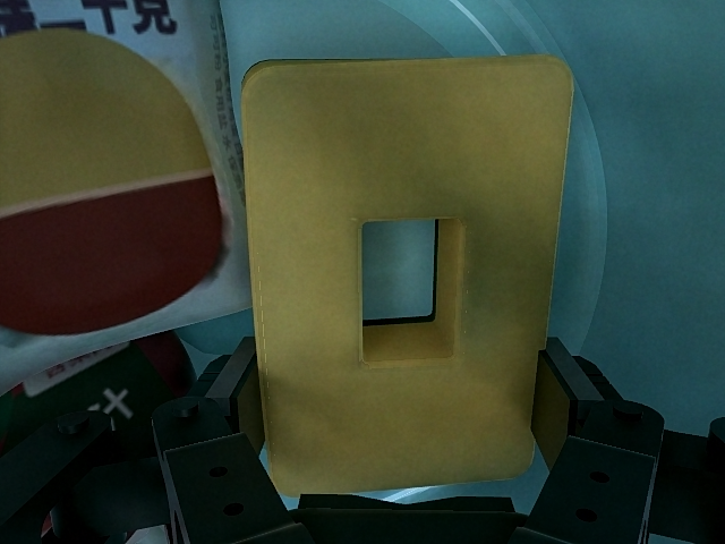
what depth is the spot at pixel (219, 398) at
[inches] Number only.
4.6

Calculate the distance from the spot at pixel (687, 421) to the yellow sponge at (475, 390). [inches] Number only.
1.8

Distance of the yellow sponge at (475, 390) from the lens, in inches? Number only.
5.5

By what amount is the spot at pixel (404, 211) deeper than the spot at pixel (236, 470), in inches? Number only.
1.5

